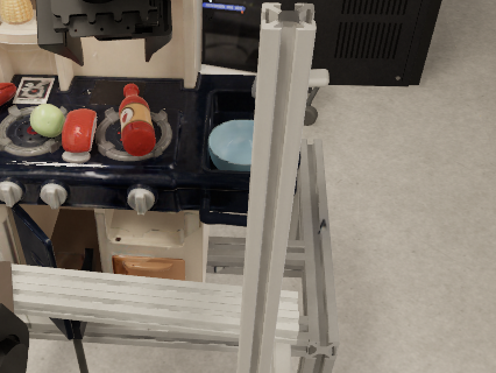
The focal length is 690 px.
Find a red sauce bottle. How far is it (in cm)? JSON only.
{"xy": [130, 120], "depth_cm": 67.0}
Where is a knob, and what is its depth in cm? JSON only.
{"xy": [141, 201], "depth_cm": 66.5}
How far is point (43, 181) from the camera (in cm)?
68.7
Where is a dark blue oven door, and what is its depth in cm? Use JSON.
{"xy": [29, 237], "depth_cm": 71.7}
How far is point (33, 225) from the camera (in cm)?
69.9
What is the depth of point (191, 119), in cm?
73.1
